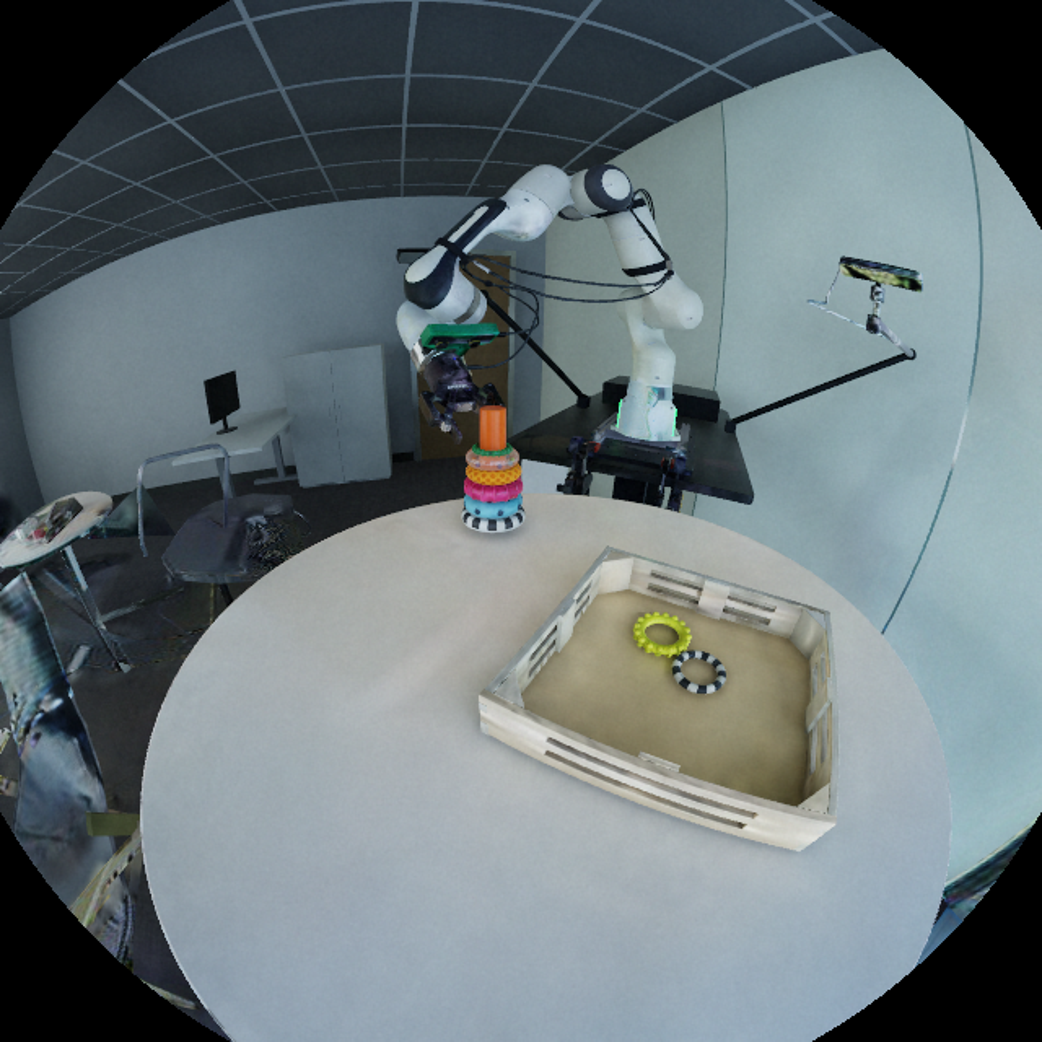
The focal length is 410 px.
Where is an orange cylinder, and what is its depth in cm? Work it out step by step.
Location: (497, 425)
Endpoints: (493, 405), (493, 450)
Span in the image = 450 - 405 = 45 px
Physical span ≈ 6.8 cm
Distance = focal length × physical span / span in the image = 410 × 6.8 / 45 = 62.0 cm
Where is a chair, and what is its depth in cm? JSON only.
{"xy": [218, 533], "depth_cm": 127.0}
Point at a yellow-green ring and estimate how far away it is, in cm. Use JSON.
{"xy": [655, 650], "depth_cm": 40.9}
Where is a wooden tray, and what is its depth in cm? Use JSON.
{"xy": [699, 762], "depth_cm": 28.9}
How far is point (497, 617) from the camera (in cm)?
47.5
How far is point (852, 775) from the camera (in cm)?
24.4
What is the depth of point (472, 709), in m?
0.355
